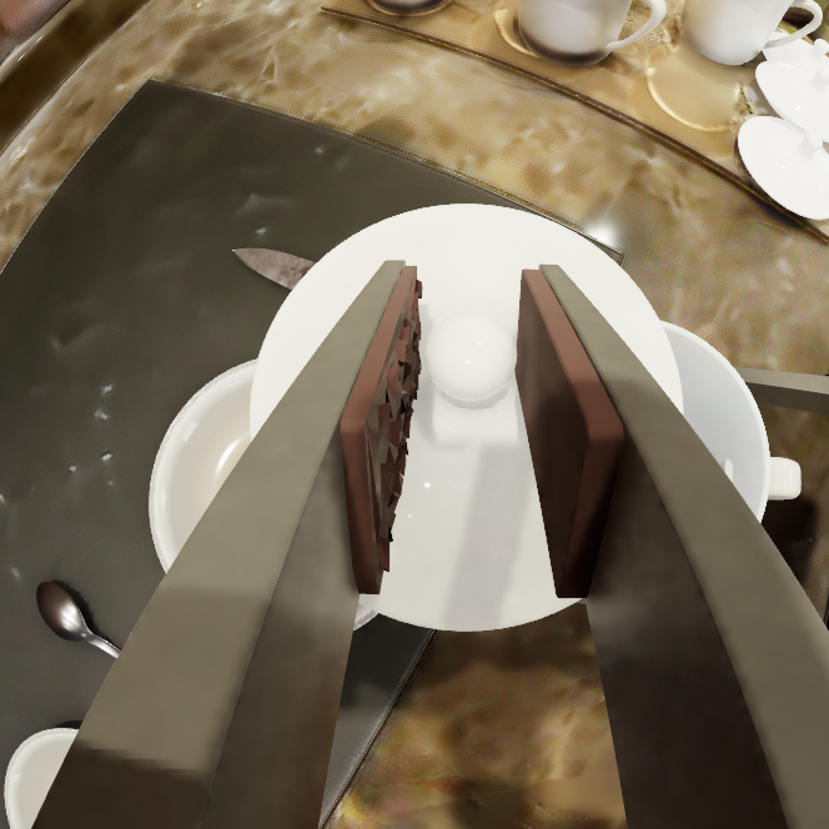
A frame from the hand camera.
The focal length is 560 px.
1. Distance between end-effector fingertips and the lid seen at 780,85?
Distance is 418 millimeters.
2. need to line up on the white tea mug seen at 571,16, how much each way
72 millimeters to the right and 124 millimeters up should do it.
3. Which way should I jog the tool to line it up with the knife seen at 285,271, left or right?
I'm going with left.
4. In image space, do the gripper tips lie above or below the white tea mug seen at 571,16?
In the image, the gripper tips are below the white tea mug seen at 571,16.
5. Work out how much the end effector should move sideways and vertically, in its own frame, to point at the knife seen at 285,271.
The in-plane displacement from the gripper axis to the knife seen at 285,271 amounts to 104 millimeters to the left and 42 millimeters down.
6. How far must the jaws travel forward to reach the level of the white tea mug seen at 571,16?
About 309 millimeters along the axis.
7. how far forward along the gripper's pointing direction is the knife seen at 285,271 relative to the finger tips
About 220 millimeters, forward only.
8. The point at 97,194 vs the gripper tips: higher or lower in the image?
In the image, the point at 97,194 appears higher than the gripper tips.
